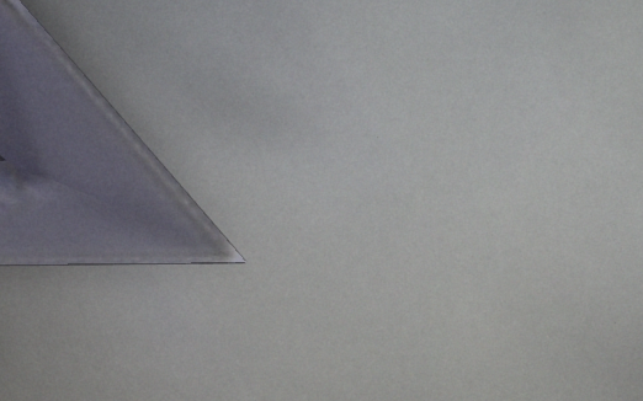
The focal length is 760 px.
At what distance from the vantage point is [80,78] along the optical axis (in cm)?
19.8

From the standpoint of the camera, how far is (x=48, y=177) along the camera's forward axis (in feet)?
0.731

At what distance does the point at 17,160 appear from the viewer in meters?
0.226

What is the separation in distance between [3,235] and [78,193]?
0.029 m

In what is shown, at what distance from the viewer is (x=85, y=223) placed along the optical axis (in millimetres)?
204

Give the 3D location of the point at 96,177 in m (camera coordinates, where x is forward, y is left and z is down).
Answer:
(0.212, 0.064, -0.006)

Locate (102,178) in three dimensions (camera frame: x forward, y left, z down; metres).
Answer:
(0.211, 0.062, -0.006)

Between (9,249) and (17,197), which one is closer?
(9,249)

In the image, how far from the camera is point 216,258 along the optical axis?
197 mm

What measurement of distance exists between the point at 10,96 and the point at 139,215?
0.052 metres

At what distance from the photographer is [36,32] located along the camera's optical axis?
19.9cm

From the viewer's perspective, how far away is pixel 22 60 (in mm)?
206

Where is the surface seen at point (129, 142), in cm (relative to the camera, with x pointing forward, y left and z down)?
(20.0, 5.1, -1.6)

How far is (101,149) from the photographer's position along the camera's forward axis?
0.206 m

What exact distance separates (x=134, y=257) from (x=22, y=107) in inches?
2.37

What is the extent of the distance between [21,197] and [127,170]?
3.3 centimetres

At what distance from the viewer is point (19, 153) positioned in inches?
8.84
